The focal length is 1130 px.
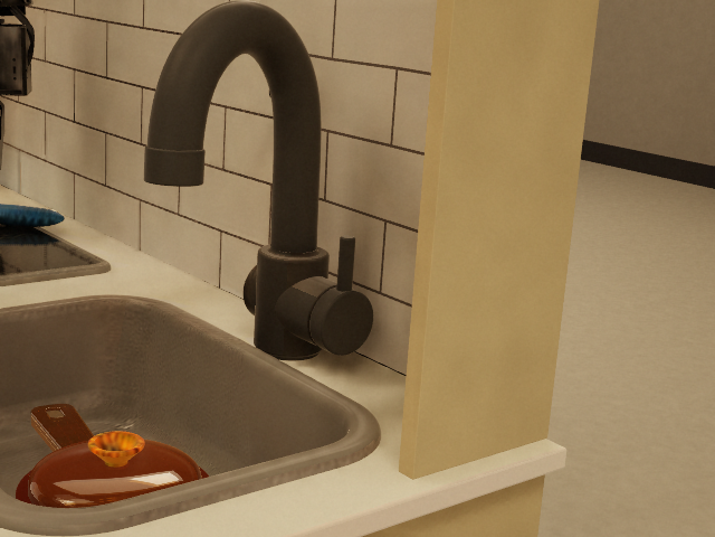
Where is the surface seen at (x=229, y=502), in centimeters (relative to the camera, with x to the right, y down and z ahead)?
(-4.7, 8.7, 41.9)

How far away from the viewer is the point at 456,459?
0.462m

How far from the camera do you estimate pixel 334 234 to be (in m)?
0.593

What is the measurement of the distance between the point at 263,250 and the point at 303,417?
94mm

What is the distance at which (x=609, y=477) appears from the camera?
2078 millimetres

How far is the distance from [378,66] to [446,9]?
14.9 centimetres

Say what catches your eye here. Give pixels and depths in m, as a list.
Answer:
- tap spout (297, 217): 0.557 m
- tap lever (343, 305): 0.540 m
- blue handled fork (16, 215): 0.776 m

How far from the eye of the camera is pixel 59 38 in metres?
0.819

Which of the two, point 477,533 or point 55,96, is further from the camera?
point 55,96

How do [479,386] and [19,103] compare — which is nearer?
[479,386]

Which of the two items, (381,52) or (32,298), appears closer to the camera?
(381,52)

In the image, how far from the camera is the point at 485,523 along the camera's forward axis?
1.583 feet

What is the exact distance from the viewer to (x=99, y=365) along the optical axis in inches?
25.42

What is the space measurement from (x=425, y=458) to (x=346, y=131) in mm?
195

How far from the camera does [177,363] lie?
0.613 m

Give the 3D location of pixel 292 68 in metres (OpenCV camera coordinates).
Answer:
(-0.031, -0.093, 0.530)

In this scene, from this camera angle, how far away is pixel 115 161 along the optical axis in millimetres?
774

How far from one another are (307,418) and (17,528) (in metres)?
0.165
